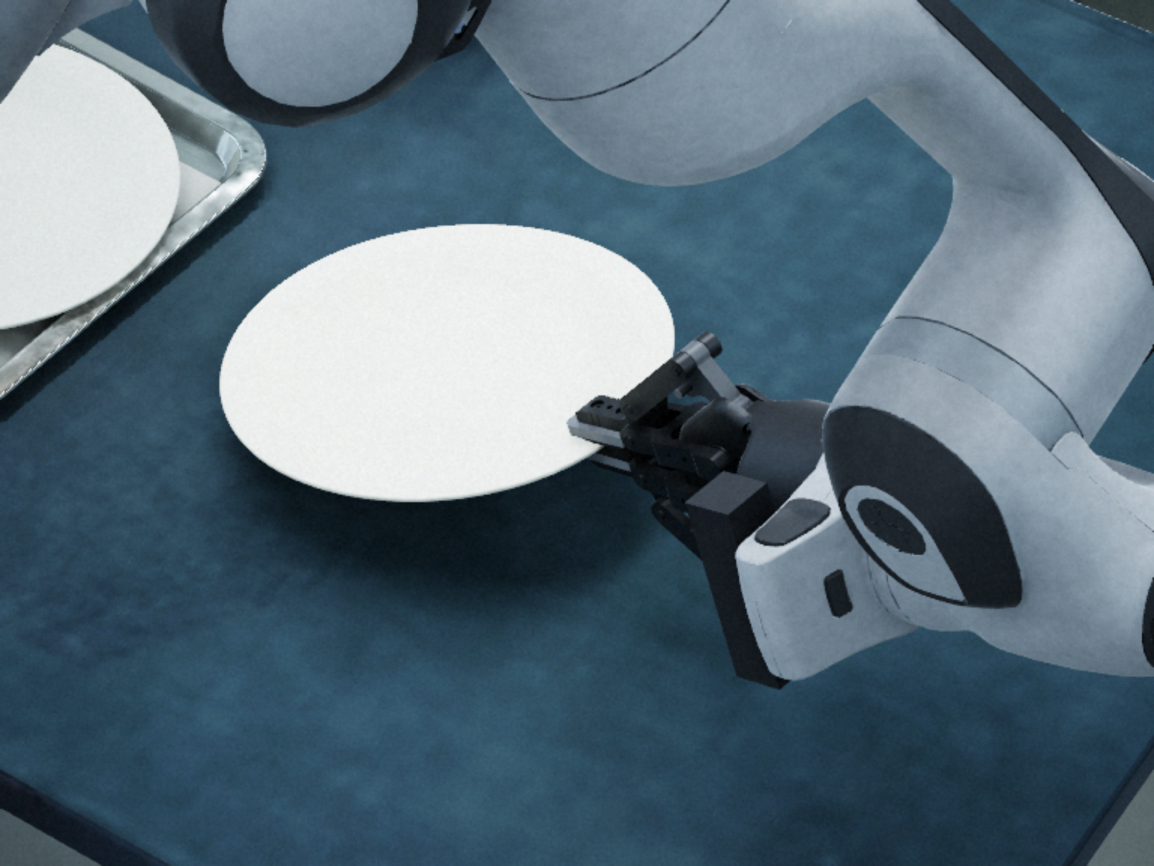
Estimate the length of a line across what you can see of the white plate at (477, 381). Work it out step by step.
Physical size ≈ 21.1 cm
Edge pixels: (221, 395), (674, 330)
Apparent size = √((674 - 221)² + (395 - 330)²) = 458 px
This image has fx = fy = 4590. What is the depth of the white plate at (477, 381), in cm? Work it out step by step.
Depth = focal length · physical size / apparent size = 4590 · 21.1 / 458 = 211.5 cm
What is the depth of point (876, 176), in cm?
227.6
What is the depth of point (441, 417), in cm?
210.2
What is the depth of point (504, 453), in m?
2.07
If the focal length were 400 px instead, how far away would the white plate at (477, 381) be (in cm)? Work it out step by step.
Depth = focal length · physical size / apparent size = 400 · 21.1 / 458 = 18.4 cm
